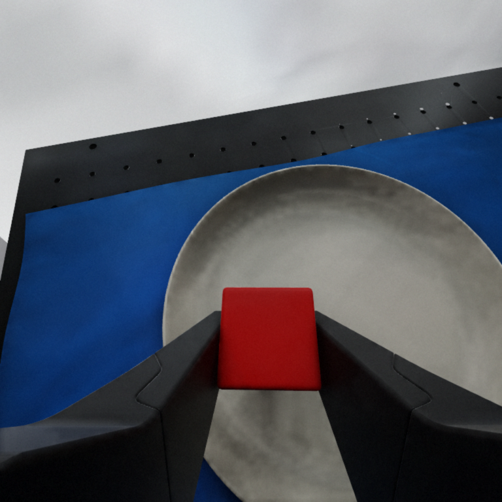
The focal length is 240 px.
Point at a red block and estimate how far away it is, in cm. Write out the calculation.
Position in the image: (256, 329)
Endpoints: (219, 338), (316, 339)
Size in the image = sqrt((316 - 219)^2 + (339 - 338)^2) = 97 px
Actual size ≈ 2.9 cm
Depth = focal length * actual size / size in the image = 240 * 2.9 / 97 = 7.2 cm
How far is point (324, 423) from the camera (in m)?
0.128
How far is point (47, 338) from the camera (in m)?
0.150
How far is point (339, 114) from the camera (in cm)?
23.7
